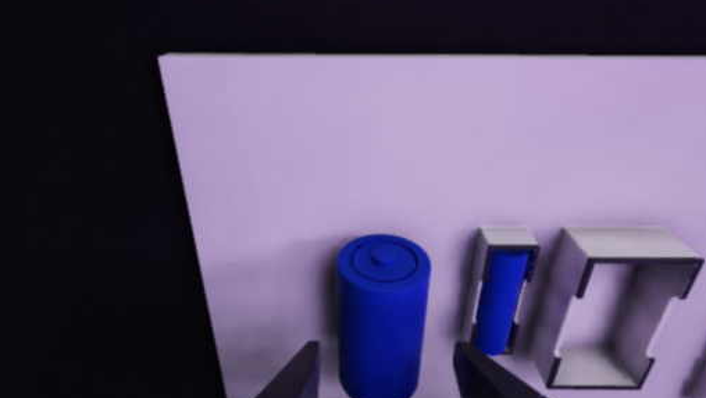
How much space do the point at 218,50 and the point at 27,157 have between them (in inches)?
3.37

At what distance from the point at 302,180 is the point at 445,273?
0.070 metres

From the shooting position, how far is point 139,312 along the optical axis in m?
0.183

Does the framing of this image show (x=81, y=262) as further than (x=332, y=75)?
Yes

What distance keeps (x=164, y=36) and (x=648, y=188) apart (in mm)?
176

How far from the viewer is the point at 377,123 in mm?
134

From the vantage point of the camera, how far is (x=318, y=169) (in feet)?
0.467

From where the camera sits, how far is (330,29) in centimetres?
12.6

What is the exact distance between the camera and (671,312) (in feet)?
0.574

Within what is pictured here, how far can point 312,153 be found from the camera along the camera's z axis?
0.458 ft

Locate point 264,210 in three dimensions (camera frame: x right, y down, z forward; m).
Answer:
(-0.033, 0.004, 0.150)

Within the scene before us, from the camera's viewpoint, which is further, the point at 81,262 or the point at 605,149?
the point at 81,262

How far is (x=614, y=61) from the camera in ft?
0.412

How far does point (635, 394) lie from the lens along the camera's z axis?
200 millimetres

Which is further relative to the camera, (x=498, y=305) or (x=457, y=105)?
(x=498, y=305)

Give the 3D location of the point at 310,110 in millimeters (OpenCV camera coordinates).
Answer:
(-14, -29, 132)
